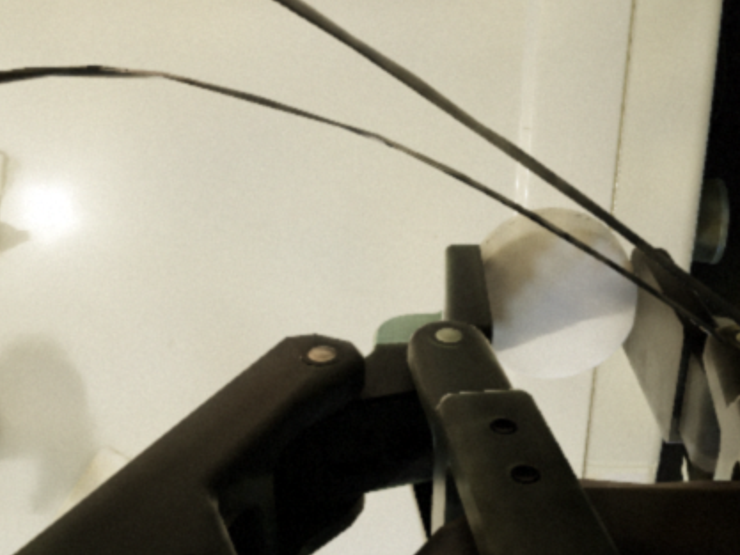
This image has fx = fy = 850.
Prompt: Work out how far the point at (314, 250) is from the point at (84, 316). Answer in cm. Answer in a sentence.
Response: The distance from the point at (314, 250) to the point at (84, 316) is 12.7 cm.

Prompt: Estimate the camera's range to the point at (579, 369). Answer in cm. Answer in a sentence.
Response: Relative to the camera, the point at (579, 369) sits at a depth of 16.7 cm.

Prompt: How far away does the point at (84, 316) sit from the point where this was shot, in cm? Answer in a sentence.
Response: The distance from the camera to the point at (84, 316) is 45.9 cm.

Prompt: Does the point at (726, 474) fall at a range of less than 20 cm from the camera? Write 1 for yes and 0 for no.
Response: 1

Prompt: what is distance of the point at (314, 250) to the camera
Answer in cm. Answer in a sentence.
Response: Looking through the camera, the point at (314, 250) is about 43.9 cm away.

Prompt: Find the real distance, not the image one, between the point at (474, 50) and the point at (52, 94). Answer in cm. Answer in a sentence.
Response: The direct distance between the point at (474, 50) and the point at (52, 94) works out to 20.3 cm.

